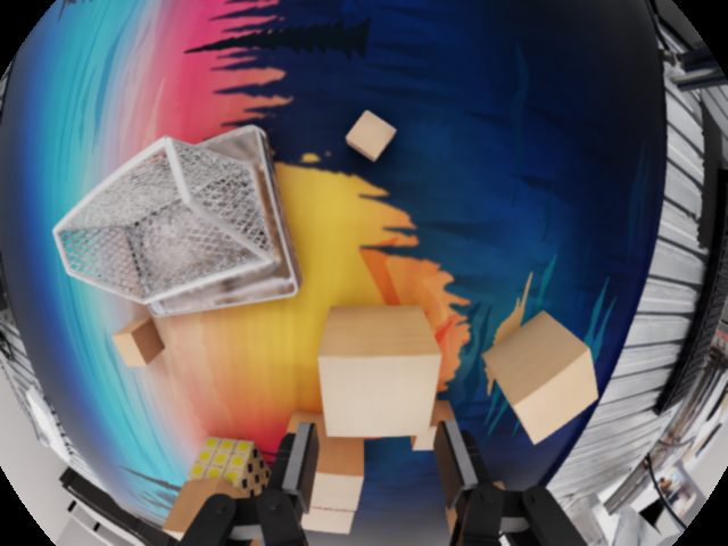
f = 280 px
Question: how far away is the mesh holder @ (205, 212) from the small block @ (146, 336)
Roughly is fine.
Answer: They're about 16 cm apart.

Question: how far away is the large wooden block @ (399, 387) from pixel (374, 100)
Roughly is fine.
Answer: They're about 16 cm apart.

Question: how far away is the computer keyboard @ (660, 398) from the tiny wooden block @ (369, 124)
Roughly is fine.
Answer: They're about 54 cm apart.

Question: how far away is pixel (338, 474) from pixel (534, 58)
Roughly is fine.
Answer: They're about 32 cm apart.

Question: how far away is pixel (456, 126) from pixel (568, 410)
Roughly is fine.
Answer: They're about 20 cm apart.

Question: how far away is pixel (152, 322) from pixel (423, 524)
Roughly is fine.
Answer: They're about 42 cm apart.

